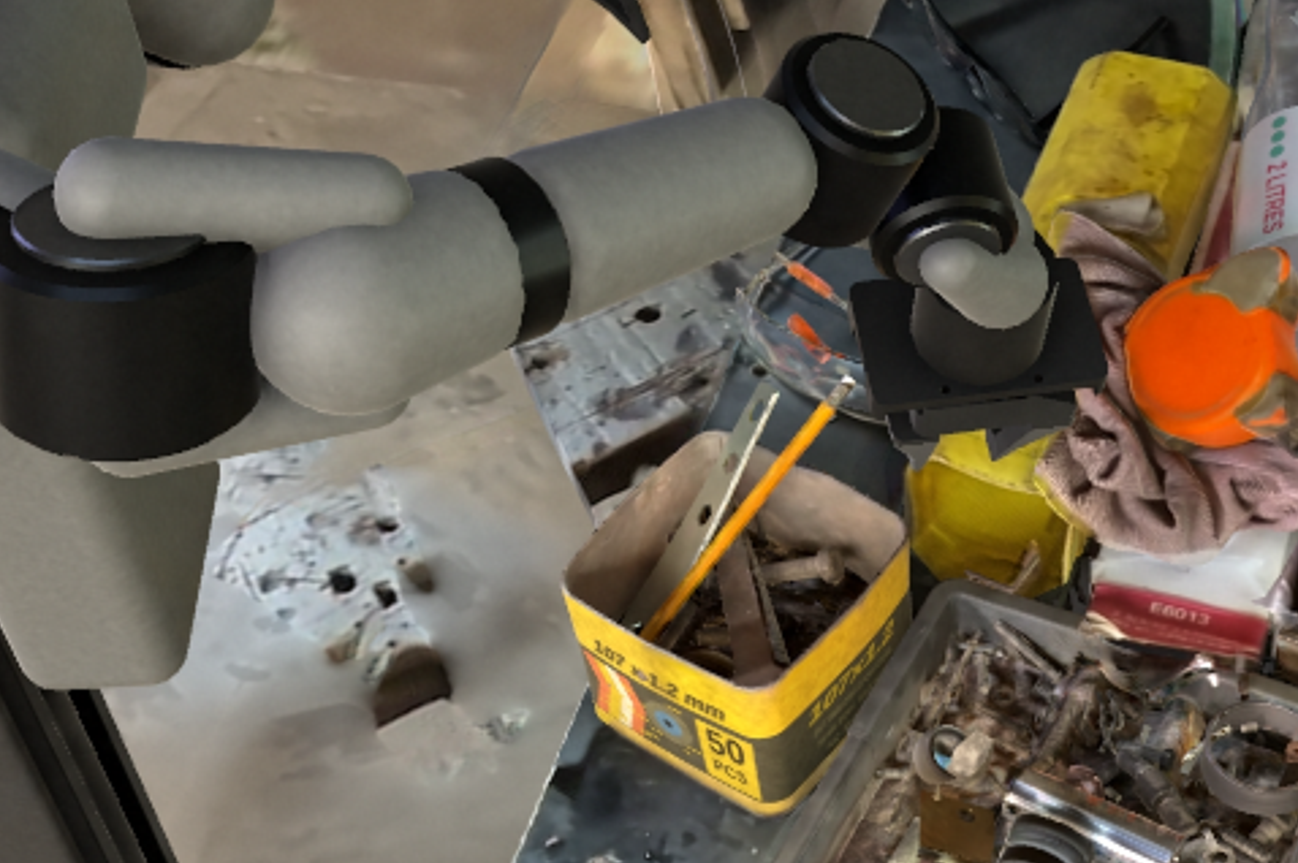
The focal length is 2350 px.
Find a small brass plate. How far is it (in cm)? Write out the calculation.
Location: (943, 820)
Opposite edges: (920, 824), (993, 842)
Apparent size = √((993 - 920)² + (842 - 824)²) = 75 px
Real size ≈ 3.8 cm
Distance from the camera = focal length · real size / apparent size = 2350 · 3.8 / 75 = 119.1 cm
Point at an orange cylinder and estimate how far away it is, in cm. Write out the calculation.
Location: (1236, 373)
Opposite edges: (1203, 271), (1238, 442)
Apparent size = √((1238 - 1203)² + (442 - 271)²) = 175 px
Real size ≈ 8.8 cm
Distance from the camera = focal length · real size / apparent size = 2350 · 8.8 / 175 = 118.2 cm
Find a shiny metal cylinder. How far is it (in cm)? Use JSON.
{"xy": [1041, 796], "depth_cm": 111.3}
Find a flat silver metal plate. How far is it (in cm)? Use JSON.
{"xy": [688, 538], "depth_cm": 120.2}
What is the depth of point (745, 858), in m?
1.157
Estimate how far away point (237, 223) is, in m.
0.728
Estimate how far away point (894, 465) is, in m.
1.320
